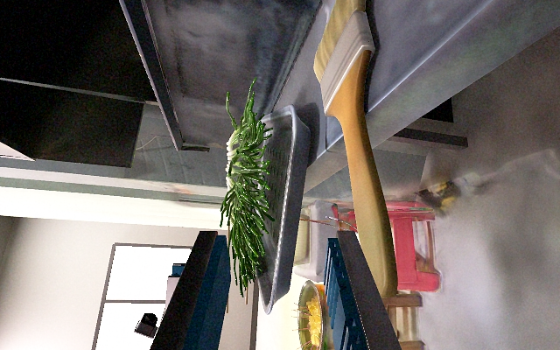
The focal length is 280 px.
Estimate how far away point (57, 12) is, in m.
0.790
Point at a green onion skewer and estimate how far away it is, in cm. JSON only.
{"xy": [234, 227], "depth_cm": 34.9}
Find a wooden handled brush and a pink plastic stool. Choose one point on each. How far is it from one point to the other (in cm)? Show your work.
Wooden handled brush: at (353, 52), depth ≈ 15.7 cm
Pink plastic stool: at (404, 275), depth ≈ 100.8 cm
Offset across the image ≈ 59.3 cm
Depth offset = 100.8 - 15.7 = 85.1 cm
Straight-line distance = √(offset across the image² + depth offset²) = √(59.3² + 85.1²) = 103.7 cm
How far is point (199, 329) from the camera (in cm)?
6.3
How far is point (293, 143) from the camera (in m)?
0.229
